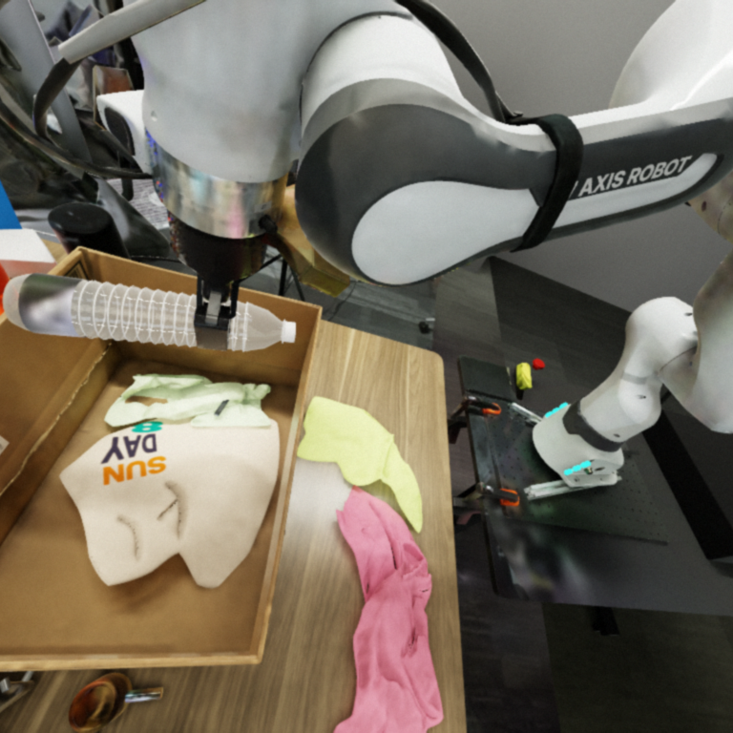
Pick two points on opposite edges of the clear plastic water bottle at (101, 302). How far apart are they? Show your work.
Physical size ≈ 5.6 cm
Edge pixels: (98, 336), (103, 282)
Apparent size = √((103 - 98)² + (336 - 282)²) = 54 px
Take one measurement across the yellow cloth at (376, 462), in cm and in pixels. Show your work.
Physical size ≈ 28.2 cm
Edge pixels: (305, 416), (418, 489)
Apparent size = √((418 - 305)² + (489 - 416)²) = 135 px
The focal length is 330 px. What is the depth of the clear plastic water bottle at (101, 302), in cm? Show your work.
Distance = focal length · physical size / apparent size = 330 · 5.6 / 54 = 34.2 cm
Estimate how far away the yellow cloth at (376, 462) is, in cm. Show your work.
Distance = focal length · physical size / apparent size = 330 · 28.2 / 135 = 68.9 cm
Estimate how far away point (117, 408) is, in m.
0.595
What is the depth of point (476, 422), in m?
0.821
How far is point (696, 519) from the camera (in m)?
0.838
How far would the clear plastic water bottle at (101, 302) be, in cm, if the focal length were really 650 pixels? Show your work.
Distance = focal length · physical size / apparent size = 650 · 5.6 / 54 = 67.4 cm
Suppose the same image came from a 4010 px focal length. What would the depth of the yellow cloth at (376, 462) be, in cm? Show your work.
Distance = focal length · physical size / apparent size = 4010 · 28.2 / 135 = 837.6 cm
